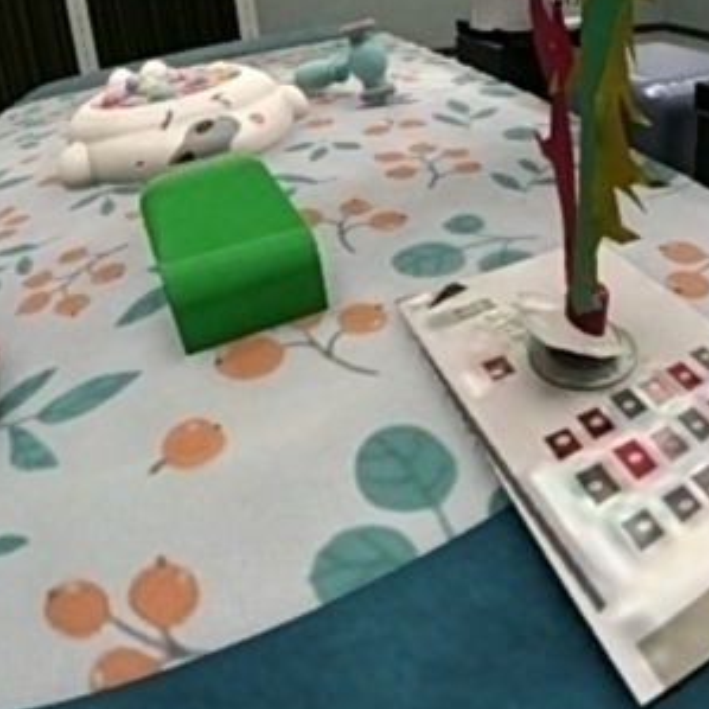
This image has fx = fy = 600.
Is the white printed flat pack at [620, 475] nearer to the camera than the light blue toy hammer at [321, 74], or the other way round?
(A) the light blue toy hammer (B) the white printed flat pack
Answer: B
Does the camera see the surface at [444, 122] at a greater distance than the green toy block at [221, 266]?
(A) Yes (B) No
Answer: A
What distance is the surface at [103, 615] from the camera at?
(A) 24 centimetres (B) 10 centimetres (C) 15 centimetres
Answer: C
Say how far the white printed flat pack at [620, 475] is from the surface at [103, 615].
(A) 7 centimetres (B) 10 centimetres (C) 23 centimetres (D) 15 centimetres
Answer: D
Give the depth of the surface at [477, 103] relative to the camera.
(A) 10 centimetres (B) 22 centimetres (C) 5 centimetres (D) 49 centimetres
Answer: D
does the surface at [316, 567] exceed 7.8 centimetres in distance from the camera
(A) Yes (B) No
Answer: A
distance camera the surface at [216, 74]
(A) 50 centimetres (B) 95 centimetres
Answer: A
Range to the surface at [676, 214]?
(A) 15 centimetres (B) 29 centimetres
Answer: B
